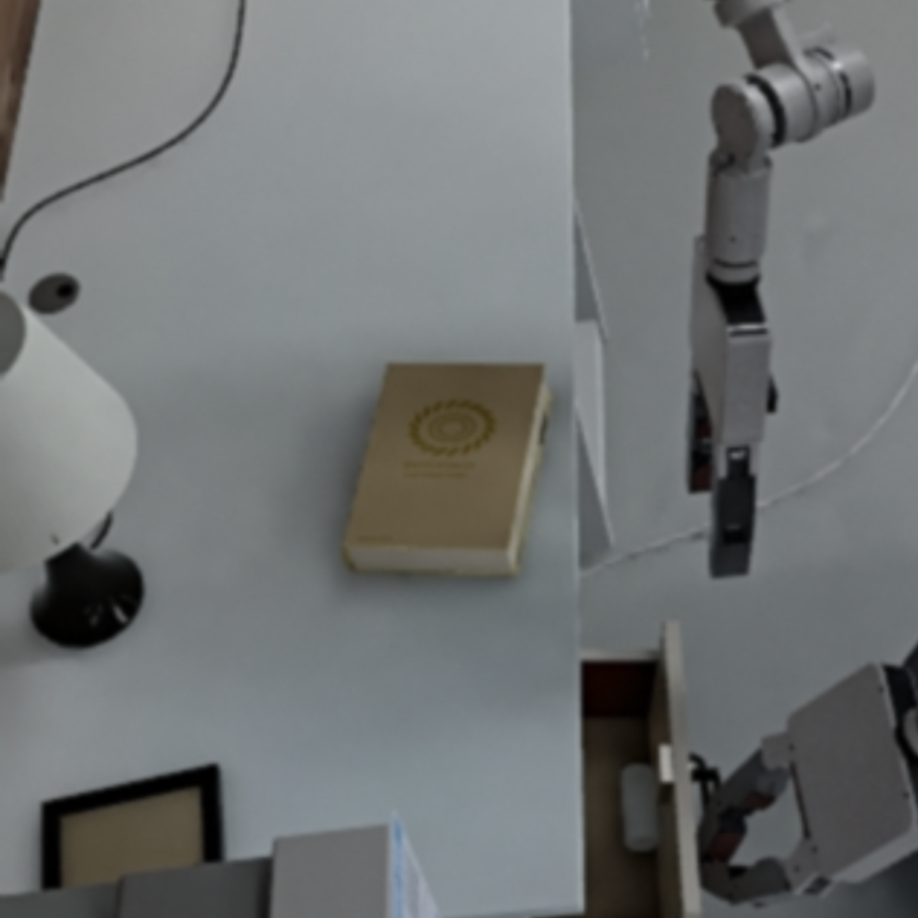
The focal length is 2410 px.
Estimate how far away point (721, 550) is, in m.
2.157
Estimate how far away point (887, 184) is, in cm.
346.0
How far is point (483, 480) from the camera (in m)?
2.214
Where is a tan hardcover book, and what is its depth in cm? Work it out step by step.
Position in the image: (445, 425)
Edges: (366, 452), (534, 484)
Apparent size = √((534 − 366)² + (484 − 452)²) = 171 px
Physical size ≈ 16.0 cm
Depth = focal length × physical size ÷ apparent size = 2410 × 16.0 ÷ 171 = 225.5 cm
